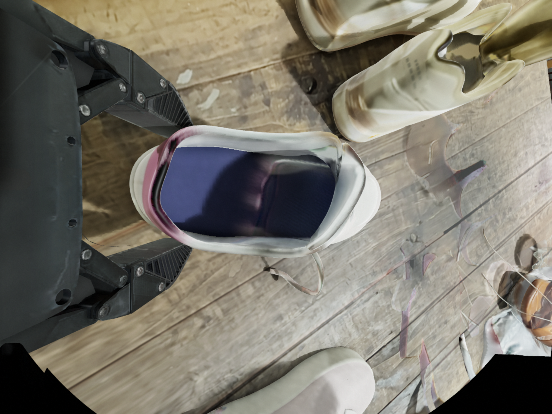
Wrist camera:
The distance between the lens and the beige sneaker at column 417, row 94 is 211mm.
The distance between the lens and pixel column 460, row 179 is 386mm.
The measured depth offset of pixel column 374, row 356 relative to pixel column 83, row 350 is 131mm.
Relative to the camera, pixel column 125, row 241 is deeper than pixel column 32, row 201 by 158mm.
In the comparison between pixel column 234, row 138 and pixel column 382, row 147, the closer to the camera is pixel column 234, row 138.
